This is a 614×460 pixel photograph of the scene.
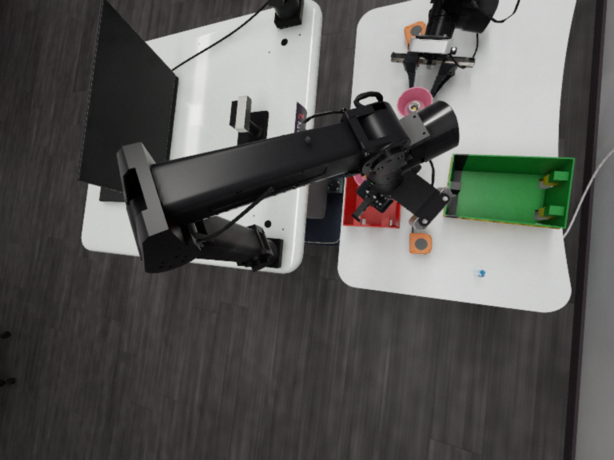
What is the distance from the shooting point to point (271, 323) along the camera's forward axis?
1.47m

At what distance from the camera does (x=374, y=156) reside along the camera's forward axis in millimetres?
280

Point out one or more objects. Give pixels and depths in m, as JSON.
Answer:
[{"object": "green crate", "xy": [516, 188], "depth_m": 0.561}, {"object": "pink lamp shade", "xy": [406, 96], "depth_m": 0.598}, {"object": "tape measure", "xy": [424, 243], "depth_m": 0.611}]

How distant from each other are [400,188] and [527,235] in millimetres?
342

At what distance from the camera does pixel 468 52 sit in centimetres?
63.9

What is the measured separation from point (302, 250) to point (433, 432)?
1.09 m

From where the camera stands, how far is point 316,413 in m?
1.35

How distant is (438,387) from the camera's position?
46.29 inches

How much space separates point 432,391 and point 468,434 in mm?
191

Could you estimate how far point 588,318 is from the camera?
97.0 cm

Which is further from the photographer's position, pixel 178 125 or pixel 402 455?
pixel 402 455

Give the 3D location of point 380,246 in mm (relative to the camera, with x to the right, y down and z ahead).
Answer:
(177, 39, 668)

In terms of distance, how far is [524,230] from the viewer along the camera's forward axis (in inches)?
22.46

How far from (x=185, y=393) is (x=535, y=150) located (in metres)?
1.93

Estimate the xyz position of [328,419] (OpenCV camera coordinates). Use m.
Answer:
(0.101, 0.902, 1.324)

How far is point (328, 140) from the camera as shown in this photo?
268 mm

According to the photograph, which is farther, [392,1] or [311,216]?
[392,1]

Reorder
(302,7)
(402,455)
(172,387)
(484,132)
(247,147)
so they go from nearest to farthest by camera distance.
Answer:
(247,147), (484,132), (302,7), (402,455), (172,387)
